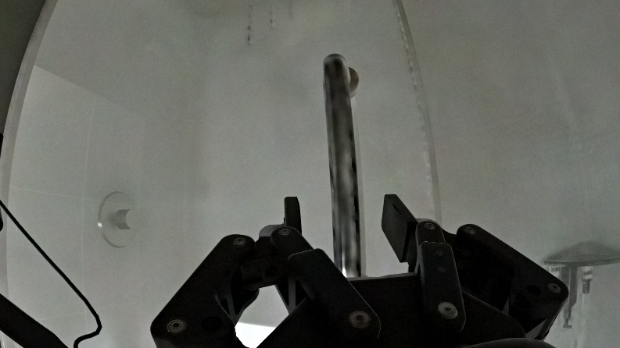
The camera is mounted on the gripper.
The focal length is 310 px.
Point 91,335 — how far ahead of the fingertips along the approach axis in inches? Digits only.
0.7
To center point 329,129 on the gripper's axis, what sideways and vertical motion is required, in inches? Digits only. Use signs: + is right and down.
(0.1, -1.2)
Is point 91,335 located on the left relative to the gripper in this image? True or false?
True.
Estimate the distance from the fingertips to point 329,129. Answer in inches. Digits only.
3.2
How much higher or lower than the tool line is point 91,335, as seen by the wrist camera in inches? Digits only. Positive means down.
5.7
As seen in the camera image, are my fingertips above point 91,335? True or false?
True.
